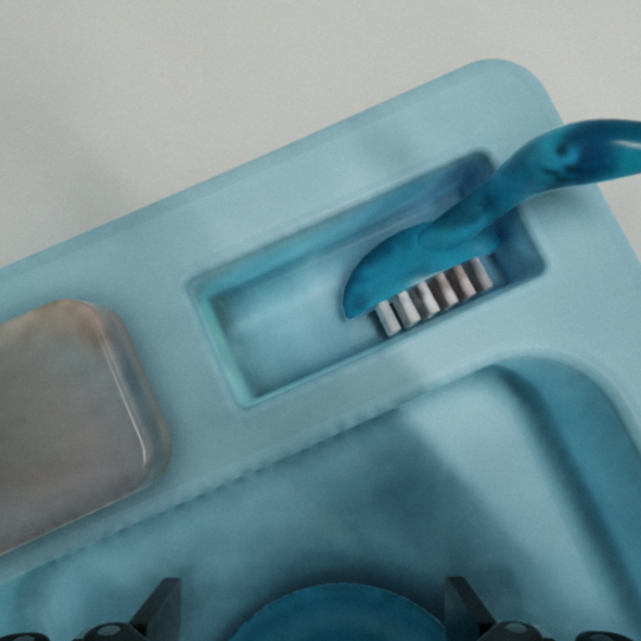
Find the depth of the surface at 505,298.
14.8 cm
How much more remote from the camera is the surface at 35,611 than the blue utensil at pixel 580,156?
7.8 cm
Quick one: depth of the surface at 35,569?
19.1 cm
